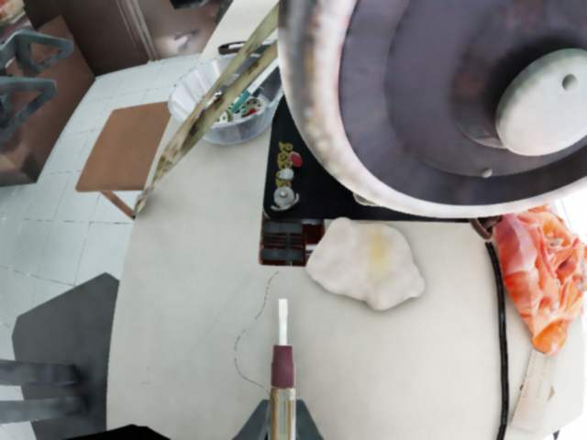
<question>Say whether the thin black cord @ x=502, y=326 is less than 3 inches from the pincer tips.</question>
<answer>No.</answer>
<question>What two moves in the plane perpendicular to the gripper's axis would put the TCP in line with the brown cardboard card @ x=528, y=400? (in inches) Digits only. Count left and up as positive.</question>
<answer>-7.0, -2.0</answer>
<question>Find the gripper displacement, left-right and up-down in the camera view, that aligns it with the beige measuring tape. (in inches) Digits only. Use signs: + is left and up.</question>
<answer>2.0, 4.8</answer>
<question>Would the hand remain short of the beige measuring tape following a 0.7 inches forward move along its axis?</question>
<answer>Yes.</answer>
